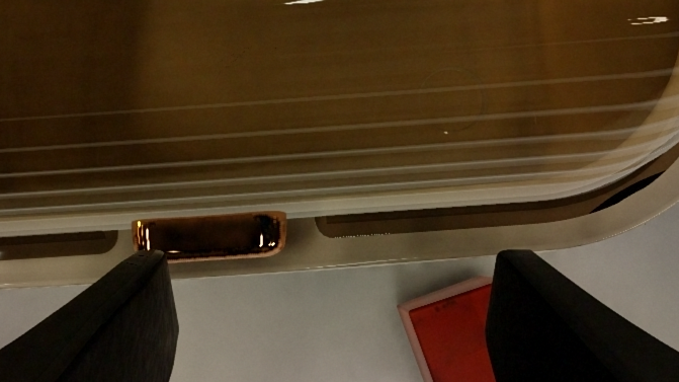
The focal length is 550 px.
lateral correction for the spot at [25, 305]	left by 16.7 cm
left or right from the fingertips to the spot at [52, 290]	left
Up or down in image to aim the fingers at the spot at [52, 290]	down
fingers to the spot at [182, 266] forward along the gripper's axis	5.1 cm
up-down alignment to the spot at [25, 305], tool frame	down by 12.4 cm
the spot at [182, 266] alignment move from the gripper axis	left by 4.5 cm, down by 2.9 cm
